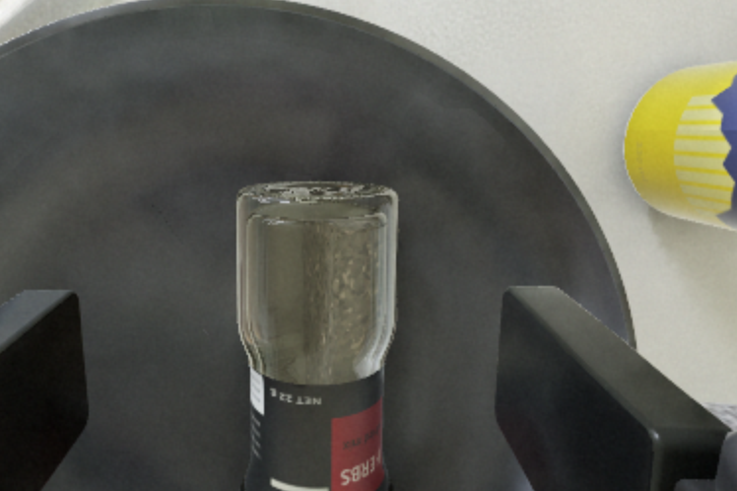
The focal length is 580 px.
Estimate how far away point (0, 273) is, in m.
0.169
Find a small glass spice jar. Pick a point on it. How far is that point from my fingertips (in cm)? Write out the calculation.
Where the fingertips would meet: pixel (293, 339), depth ≈ 8.9 cm
Small glass spice jar: pixel (316, 430), depth ≈ 14.4 cm
Forward = object depth − fingertip depth = 14.4 − 8.9 = 5.5 cm
Right of the fingertips ≈ 0.3 cm
Down from the fingertips ≈ 3.6 cm
Distance = √(forward² + right² + down²) = √(5.5² + 0.3² + 3.6²) = 6.6 cm
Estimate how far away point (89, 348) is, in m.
0.178
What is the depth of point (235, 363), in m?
0.182
